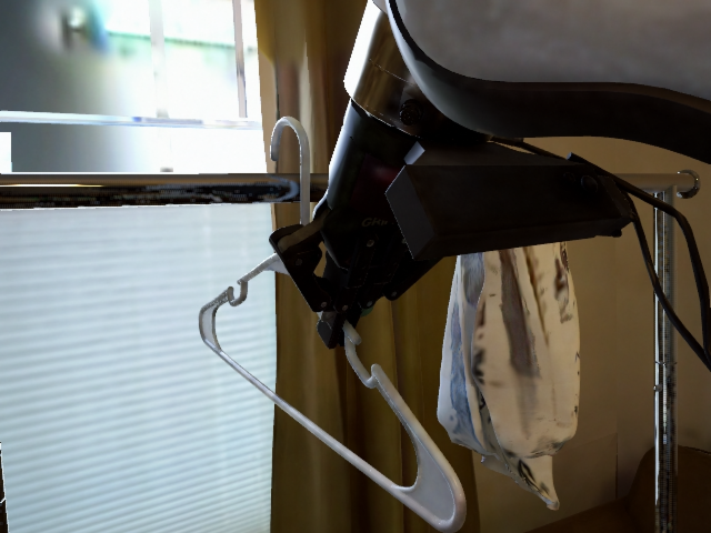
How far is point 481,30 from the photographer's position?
0.163 m

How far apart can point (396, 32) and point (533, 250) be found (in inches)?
15.61

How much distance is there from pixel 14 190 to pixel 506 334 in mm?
403

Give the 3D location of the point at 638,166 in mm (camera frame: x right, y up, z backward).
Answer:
(970, 345, -2141)

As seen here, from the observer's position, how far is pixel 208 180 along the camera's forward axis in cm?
43.1

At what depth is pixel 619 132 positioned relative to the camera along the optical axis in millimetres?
160

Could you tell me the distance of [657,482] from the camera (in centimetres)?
75.1

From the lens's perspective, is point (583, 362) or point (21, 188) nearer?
point (21, 188)

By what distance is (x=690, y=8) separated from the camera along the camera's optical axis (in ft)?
0.452

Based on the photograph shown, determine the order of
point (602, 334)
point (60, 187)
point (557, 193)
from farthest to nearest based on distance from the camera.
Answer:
point (602, 334) > point (60, 187) > point (557, 193)

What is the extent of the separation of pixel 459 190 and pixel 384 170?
2.46 inches

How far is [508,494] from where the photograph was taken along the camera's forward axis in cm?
200.2

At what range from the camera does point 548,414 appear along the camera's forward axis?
1.829 ft

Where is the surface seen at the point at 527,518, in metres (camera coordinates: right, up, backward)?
(0.567, -0.831, -2.062)

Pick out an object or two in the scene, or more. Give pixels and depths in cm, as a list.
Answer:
- chrome clothes rack [286, 187]: 46.1 cm
- patterned cloth [491, 409]: 57.5 cm
- white plastic hanger [427, 494]: 37.0 cm

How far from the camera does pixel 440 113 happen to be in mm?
300

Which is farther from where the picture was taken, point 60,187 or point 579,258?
point 579,258

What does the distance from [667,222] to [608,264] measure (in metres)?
1.599
